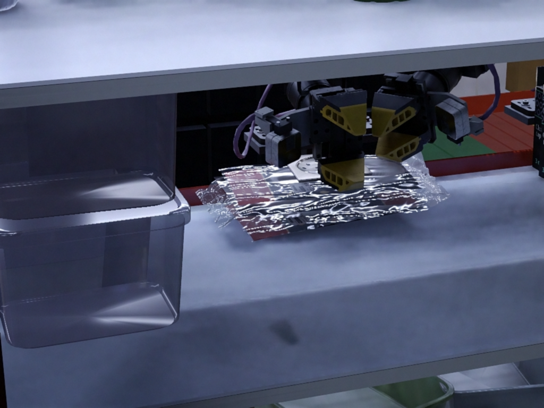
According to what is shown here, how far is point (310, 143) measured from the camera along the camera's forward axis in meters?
1.585

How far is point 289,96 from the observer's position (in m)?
1.650

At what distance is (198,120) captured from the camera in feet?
9.902

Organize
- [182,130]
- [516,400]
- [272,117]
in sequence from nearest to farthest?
[272,117] → [516,400] → [182,130]

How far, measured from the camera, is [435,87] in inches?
66.31

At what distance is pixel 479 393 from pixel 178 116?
4.761 ft

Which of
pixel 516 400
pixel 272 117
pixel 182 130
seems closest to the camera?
pixel 272 117

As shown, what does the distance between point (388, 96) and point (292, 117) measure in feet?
0.499

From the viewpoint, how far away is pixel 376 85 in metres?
3.101

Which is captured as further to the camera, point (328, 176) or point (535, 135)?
point (535, 135)

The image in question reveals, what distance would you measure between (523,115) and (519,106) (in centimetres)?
2.2

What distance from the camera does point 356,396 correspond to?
179.8cm

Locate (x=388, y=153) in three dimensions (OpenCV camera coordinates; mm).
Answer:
(155, -67, 1634)

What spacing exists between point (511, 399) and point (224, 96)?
145.1 cm

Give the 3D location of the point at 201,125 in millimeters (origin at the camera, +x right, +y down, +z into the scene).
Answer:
(-174, -192, 3016)

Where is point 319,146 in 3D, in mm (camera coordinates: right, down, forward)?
(61, -74, 1586)

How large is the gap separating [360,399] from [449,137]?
416 mm

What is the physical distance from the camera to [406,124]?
168.7 cm

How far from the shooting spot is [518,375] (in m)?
1.856

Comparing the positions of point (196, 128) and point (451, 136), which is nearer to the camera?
point (451, 136)

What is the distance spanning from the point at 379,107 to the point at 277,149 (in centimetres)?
17.6

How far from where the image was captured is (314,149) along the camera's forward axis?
5.214 feet

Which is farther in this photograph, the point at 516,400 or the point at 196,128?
the point at 196,128
